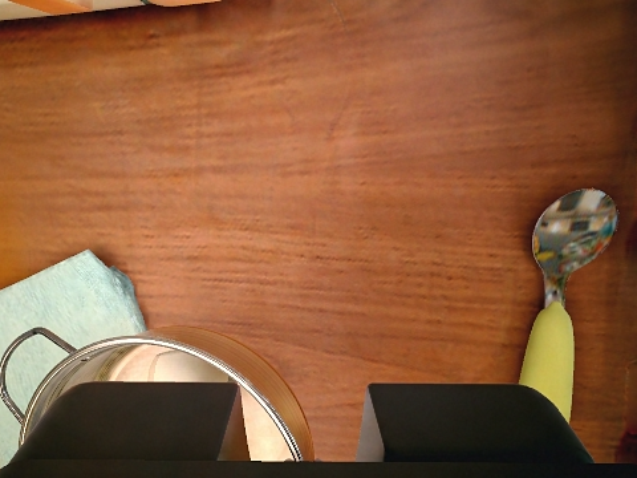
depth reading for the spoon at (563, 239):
19.7 cm
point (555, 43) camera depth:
19.4 cm
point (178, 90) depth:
21.7 cm
